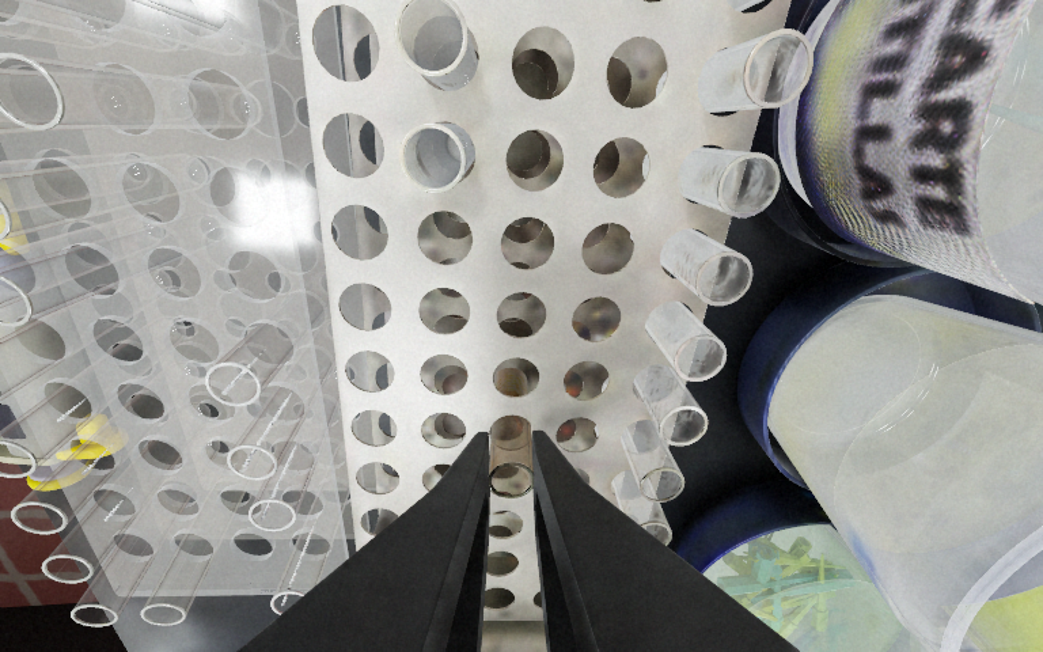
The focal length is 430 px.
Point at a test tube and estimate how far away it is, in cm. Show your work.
Pixel: (505, 484)
Edge pixels: (511, 415), (511, 498)
Apparent size = 498 - 415 = 83 px
Physical size ≈ 2.2 cm
Depth = focal length × physical size / apparent size = 430 × 2.2 / 83 = 11.4 cm
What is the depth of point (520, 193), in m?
0.098
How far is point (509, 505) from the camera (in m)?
0.137
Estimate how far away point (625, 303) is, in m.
0.110
